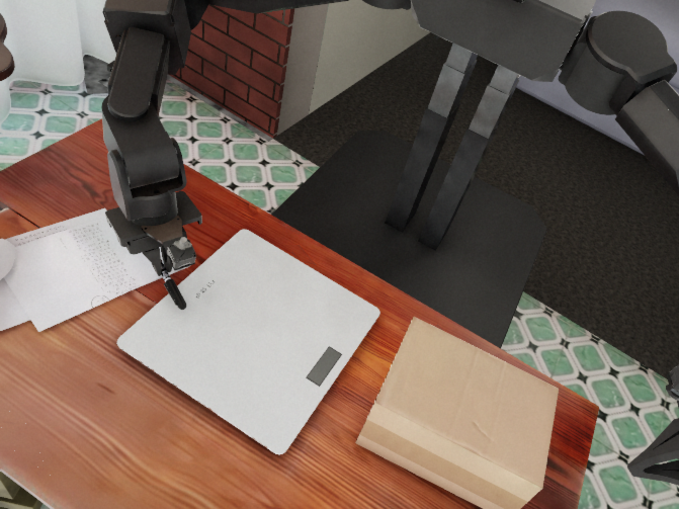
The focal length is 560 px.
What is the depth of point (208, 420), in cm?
69.9
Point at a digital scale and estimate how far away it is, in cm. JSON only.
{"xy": [274, 336], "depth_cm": 78.1}
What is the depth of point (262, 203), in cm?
165.5
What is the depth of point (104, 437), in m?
0.655
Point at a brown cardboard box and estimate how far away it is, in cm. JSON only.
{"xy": [439, 380], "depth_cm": 68.6}
